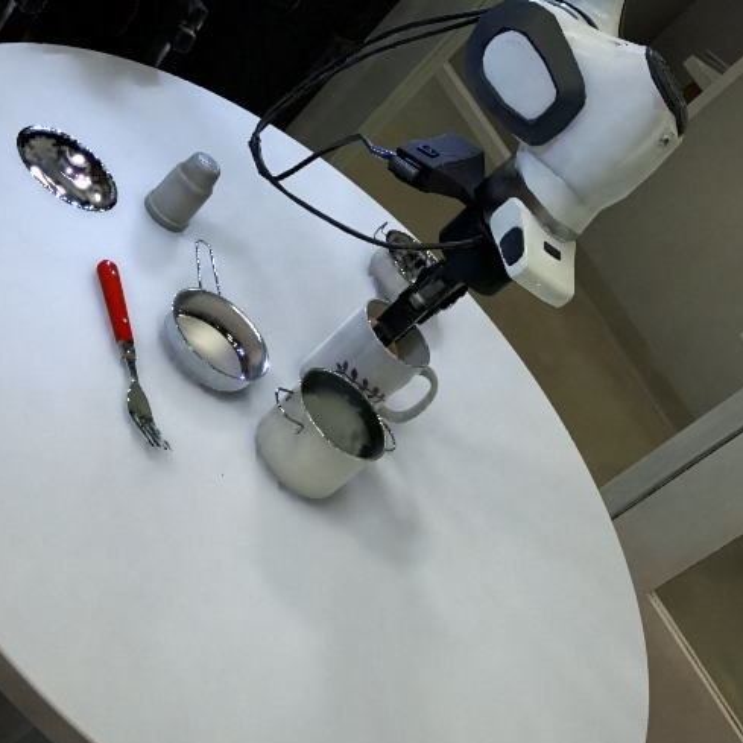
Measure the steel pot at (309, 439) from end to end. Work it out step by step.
True size ~ 9.1 cm
Opposite edges: (289, 390), (349, 478)
Apparent size = sqrt((349 - 289)**2 + (478 - 390)**2) = 107 px
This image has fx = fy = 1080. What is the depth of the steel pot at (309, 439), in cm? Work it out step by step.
Depth = focal length * true size / apparent size = 1080 * 9.1 / 107 = 91.9 cm
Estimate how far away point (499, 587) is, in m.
1.075
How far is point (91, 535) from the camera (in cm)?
73.4
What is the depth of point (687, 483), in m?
2.193
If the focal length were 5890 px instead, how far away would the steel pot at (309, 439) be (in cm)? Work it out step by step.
Depth = focal length * true size / apparent size = 5890 * 9.1 / 107 = 500.9 cm
